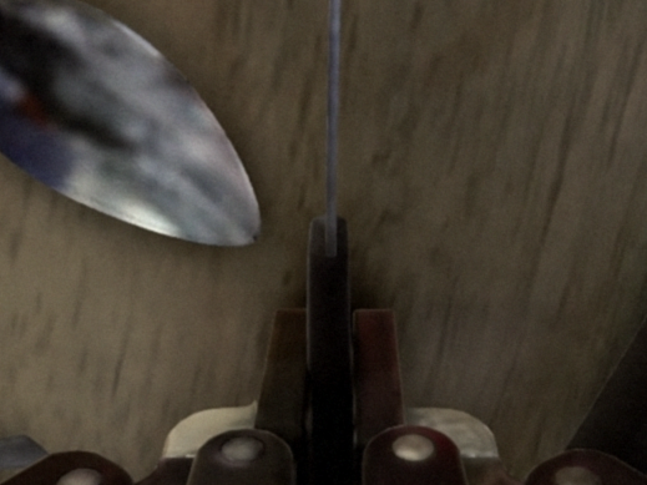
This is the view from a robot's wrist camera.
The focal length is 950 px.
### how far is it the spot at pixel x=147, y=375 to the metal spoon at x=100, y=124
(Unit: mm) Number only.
45

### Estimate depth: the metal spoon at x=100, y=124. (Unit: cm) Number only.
14.6

